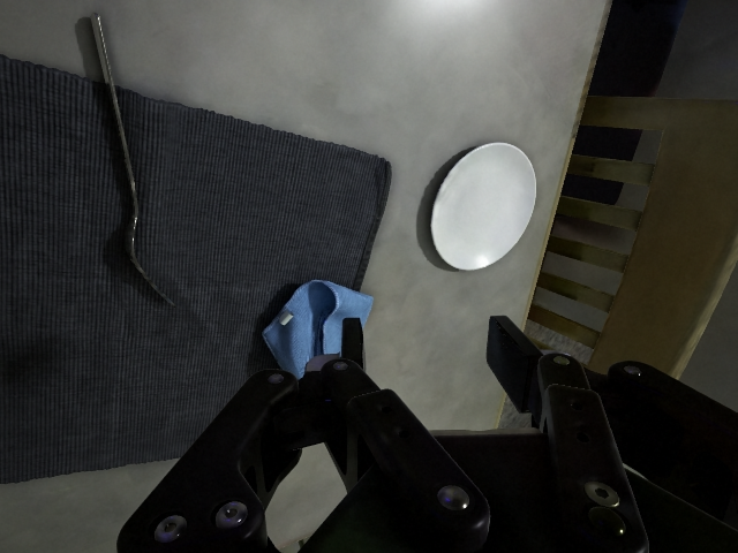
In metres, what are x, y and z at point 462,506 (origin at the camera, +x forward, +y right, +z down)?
(0.066, 0.015, 0.038)

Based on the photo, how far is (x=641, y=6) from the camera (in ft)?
2.686

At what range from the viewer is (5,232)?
0.883 ft

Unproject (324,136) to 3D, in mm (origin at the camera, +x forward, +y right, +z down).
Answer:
(338, -37, -117)

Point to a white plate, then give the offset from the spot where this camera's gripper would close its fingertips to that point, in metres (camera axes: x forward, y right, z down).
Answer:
(504, 186), offset (0.272, 0.126, -0.123)

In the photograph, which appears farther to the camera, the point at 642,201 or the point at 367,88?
the point at 642,201

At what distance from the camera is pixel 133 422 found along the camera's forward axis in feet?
1.204

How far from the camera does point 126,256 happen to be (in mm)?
304

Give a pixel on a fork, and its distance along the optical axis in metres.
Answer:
[130, 226], 0.289 metres

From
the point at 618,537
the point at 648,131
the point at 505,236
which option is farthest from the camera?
the point at 648,131

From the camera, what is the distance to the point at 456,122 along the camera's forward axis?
1.274 ft

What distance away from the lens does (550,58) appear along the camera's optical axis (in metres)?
0.405

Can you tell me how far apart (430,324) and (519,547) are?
0.423 metres

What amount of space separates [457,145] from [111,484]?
0.468 metres

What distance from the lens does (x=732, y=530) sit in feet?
0.232

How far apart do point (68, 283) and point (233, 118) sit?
0.563 ft

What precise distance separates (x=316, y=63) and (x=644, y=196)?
122.0 cm

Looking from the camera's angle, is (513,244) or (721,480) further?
(513,244)

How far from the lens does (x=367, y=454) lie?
98mm
